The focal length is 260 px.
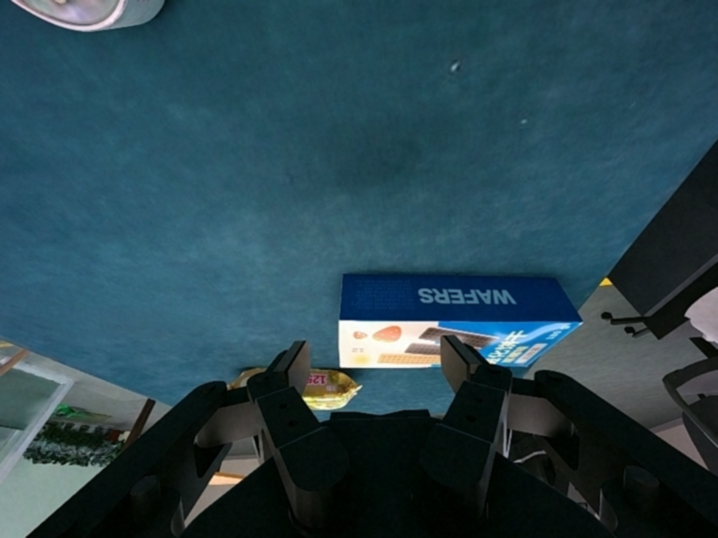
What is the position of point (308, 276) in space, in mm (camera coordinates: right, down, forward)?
(-49, 8, 248)

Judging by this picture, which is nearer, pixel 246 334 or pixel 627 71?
pixel 627 71

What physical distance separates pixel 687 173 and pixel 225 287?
14.91 inches

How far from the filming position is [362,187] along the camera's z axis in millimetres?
179

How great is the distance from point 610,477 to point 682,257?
34.4cm

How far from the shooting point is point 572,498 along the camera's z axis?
19.5 cm

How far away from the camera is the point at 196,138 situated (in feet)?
0.505

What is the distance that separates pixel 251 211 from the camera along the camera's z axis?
0.631 ft

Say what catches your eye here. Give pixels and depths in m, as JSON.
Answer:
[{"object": "cookie box", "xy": [505, 327], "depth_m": 0.222}]

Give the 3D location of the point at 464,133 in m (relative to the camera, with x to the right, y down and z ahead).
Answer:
(0.063, -0.082, 0.154)

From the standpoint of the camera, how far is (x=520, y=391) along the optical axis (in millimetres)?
93

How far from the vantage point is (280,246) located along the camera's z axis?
0.716 feet

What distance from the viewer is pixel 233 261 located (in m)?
0.231

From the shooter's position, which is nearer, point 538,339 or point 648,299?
point 538,339

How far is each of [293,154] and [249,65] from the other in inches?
1.84

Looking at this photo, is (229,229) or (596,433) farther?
(229,229)

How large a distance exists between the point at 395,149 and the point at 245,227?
0.128 m

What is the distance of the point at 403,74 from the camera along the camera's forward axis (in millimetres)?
133
